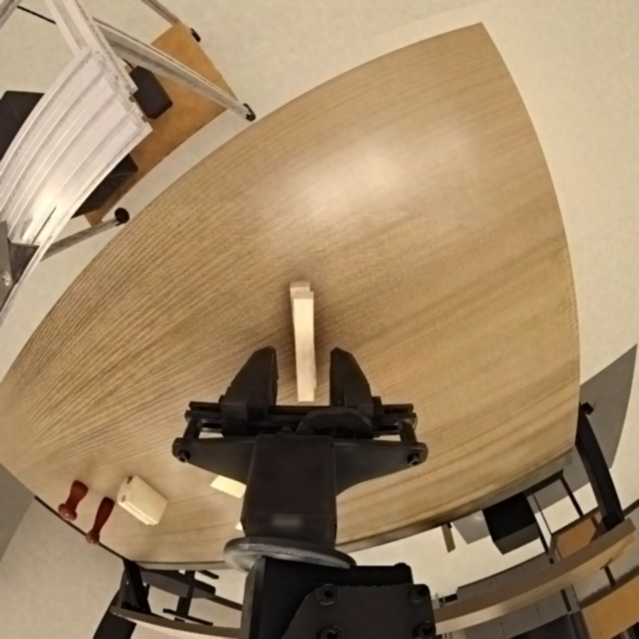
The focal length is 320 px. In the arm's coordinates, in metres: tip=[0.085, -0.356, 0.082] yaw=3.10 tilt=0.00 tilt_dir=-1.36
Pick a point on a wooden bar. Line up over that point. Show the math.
Wooden bar: pixel (305, 359)
Spot straight below the gripper: (304, 353)
Gap right in the image ≈ 0.001 m
Gap up in the image ≈ -0.004 m
Image right, in the arm's axes = (cos(yaw), sin(yaw)) = (cos(3.10), sin(3.10)) = (-0.999, 0.042)
Image up, in the arm's axes = (-sin(yaw), cos(yaw)) = (-0.042, -0.999)
Move = gap right × image right + gap up × image up = 0.001 × (-0.999, 0.042) + (-0.004) × (-0.042, -0.999) = (-0.001, 0.004) m
Goal = tip + move = (0.085, -0.356) + (-0.001, 0.004) = (0.084, -0.352) m
Length of the move = √((-0.001)² + 0.004²) = 0.004 m
Lined up already (within 0.02 m)? 0.004 < 0.02, so yes
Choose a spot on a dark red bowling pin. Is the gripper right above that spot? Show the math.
Dark red bowling pin: pixel (107, 507)
Spot straight below the gripper: (304, 353)
Gap right in the image ≈ -0.264 m
Gap up in the image ≈ -0.257 m
Image right, in the arm's axes = (cos(yaw), sin(yaw)) = (cos(3.10), sin(3.10)) = (-0.999, 0.042)
Image up, in the arm's axes = (-sin(yaw), cos(yaw)) = (-0.042, -0.999)
Move = gap right × image right + gap up × image up = -0.264 × (-0.999, 0.042) + (-0.257) × (-0.042, -0.999) = (0.275, 0.246) m
Goal = tip + move = (0.085, -0.356) + (0.275, 0.246) = (0.360, -0.110) m
Length of the move = √(0.275² + 0.246²) = 0.369 m
Lined up (within 0.02 m)? 0.369 ≥ 0.02, so no
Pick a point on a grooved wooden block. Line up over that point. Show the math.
Grooved wooden block: pixel (154, 501)
Spot straight below the gripper: (304, 353)
Gap right in the image ≈ -0.171 m
Gap up in the image ≈ -0.209 m
Image right, in the arm's axes = (cos(yaw), sin(yaw)) = (cos(3.10), sin(3.10)) = (-0.999, 0.042)
Image up, in the arm's axes = (-sin(yaw), cos(yaw)) = (-0.042, -0.999)
Move = gap right × image right + gap up × image up = -0.171 × (-0.999, 0.042) + (-0.209) × (-0.042, -0.999) = (0.180, 0.202) m
Goal = tip + move = (0.085, -0.356) + (0.180, 0.202) = (0.265, -0.154) m
Length of the move = √(0.180² + 0.202²) = 0.271 m
Lined up already (within 0.02 m)? 0.271 ≥ 0.02, so no
